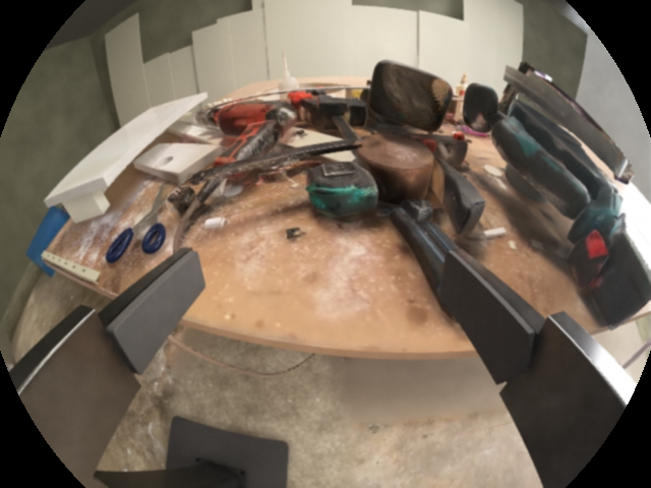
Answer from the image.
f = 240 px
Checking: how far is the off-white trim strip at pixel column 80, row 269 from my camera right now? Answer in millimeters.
181 millimeters
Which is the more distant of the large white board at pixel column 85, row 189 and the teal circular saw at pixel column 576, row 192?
The large white board
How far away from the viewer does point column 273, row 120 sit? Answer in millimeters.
294 millimeters
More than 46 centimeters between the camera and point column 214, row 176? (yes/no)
No
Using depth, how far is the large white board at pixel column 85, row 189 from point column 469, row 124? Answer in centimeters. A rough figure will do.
55 centimeters
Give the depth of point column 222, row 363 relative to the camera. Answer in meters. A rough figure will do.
0.21 meters
